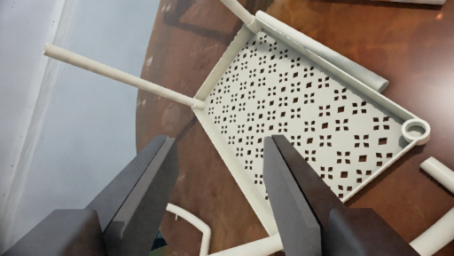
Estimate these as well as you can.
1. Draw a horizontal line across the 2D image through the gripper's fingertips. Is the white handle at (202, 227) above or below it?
Below.
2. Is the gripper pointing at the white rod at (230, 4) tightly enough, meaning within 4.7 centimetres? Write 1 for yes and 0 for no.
0
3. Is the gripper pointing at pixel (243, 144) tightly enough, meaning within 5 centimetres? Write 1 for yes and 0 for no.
0
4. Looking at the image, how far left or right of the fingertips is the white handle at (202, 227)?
Left: 0.037 metres.
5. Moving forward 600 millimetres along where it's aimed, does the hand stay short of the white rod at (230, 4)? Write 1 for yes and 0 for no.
0
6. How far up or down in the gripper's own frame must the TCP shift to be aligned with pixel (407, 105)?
Down: 0.018 metres.
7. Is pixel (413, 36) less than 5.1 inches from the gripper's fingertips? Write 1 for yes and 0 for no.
0
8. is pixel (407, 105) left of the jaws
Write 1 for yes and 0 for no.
0
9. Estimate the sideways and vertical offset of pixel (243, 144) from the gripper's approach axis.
Right: 0.031 metres and down: 0.107 metres.
